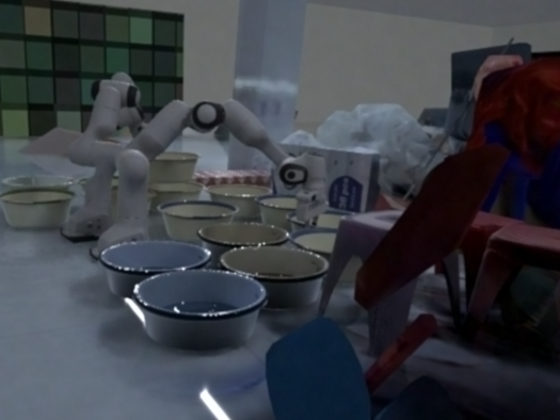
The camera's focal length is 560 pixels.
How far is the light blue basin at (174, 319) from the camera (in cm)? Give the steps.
Real span ≈ 28.4 cm
Opposite edges: (141, 310), (258, 310)
Span in the image = 258 - 141 = 117 px
Distance = focal length × real span / span in the image = 560 × 28.4 / 117 = 135.9 cm
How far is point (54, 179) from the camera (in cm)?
305.8
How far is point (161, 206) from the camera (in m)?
2.47
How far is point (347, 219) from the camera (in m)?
1.47
